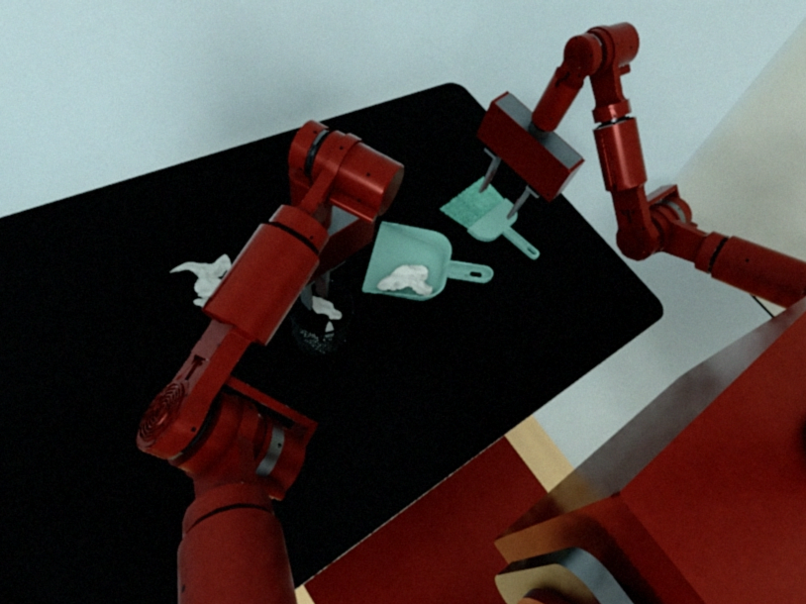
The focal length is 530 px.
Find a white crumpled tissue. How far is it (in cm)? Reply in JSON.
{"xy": [397, 280], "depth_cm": 91.0}
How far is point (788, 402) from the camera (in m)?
0.352
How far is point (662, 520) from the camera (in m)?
0.290
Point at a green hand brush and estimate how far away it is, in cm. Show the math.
Position in the image: (457, 211)
Opposite edges: (461, 193), (533, 259)
Size in pixels = sqrt((533 - 461)**2 + (259 - 193)**2) = 98 px
True size ~ 19.4 cm
Distance = focal length * true size / size in pixels = 530 * 19.4 / 98 = 104.9 cm
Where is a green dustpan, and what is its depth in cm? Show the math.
Position in the image: (403, 249)
Opposite edges: (371, 256), (491, 278)
Size in pixels = sqrt((491 - 371)**2 + (278 - 256)**2) = 122 px
True size ~ 21.4 cm
Distance = focal length * true size / size in pixels = 530 * 21.4 / 122 = 93.0 cm
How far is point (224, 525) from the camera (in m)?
0.338
